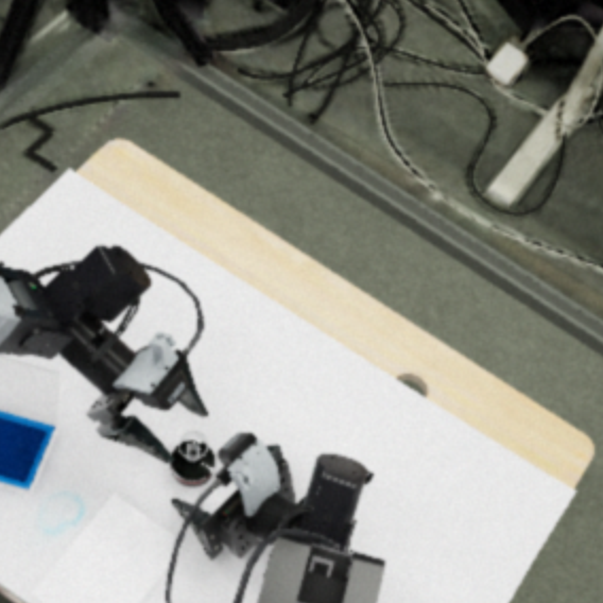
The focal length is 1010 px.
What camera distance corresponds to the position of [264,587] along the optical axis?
75.6cm

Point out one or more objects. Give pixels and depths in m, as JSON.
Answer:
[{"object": "white paper sheet", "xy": [124, 576], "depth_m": 1.118}]

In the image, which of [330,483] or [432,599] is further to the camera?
[432,599]

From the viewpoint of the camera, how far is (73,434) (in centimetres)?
120.7

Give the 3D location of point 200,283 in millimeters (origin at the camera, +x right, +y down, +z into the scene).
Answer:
(-132, -22, 1344)

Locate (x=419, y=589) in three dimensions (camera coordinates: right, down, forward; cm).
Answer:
(13.8, 33.6, 115.0)

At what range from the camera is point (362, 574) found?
0.774 m

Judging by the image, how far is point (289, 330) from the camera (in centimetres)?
132.2

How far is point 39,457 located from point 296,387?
1.067ft

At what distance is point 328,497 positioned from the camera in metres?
1.024

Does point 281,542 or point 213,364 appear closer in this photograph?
point 281,542

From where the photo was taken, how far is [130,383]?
1.041 meters

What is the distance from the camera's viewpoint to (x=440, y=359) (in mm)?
1348

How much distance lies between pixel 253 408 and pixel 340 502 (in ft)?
0.859

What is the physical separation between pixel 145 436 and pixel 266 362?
253mm

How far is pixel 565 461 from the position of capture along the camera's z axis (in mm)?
1287

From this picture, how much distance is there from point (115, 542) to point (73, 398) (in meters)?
0.194

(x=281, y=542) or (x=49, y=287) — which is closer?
(x=281, y=542)
